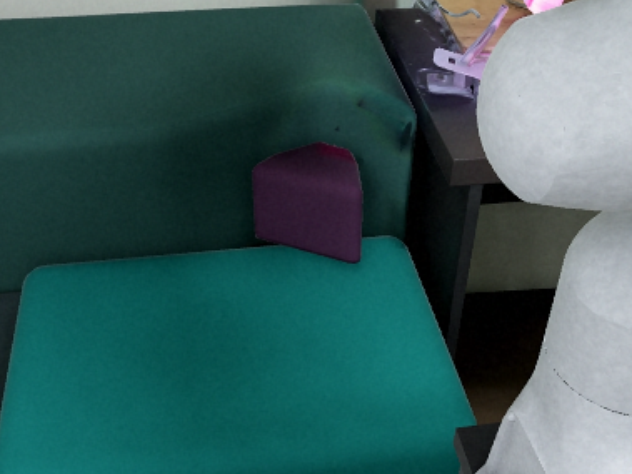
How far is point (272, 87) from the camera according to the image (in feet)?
3.90

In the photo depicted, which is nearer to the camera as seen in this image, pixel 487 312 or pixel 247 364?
pixel 247 364

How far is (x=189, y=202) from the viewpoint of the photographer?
1.19 metres

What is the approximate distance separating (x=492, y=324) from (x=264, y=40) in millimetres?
927

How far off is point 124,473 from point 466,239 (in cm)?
51.7

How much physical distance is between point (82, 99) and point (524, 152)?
0.87 m

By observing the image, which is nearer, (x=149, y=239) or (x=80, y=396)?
(x=80, y=396)

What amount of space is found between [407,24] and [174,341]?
62.9 centimetres

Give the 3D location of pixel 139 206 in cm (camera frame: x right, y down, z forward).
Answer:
(-23.9, -4.2, 115.9)

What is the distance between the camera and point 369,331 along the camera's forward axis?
1072 mm

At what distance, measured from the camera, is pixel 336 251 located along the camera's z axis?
1174 millimetres

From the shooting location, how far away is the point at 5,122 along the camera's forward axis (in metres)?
1.10

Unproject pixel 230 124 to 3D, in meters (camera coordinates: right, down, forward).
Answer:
(-0.115, -0.152, 1.153)

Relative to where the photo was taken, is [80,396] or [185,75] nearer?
[80,396]

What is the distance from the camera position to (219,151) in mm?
1166

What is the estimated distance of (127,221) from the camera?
117.1cm

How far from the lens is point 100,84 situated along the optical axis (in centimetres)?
118.6
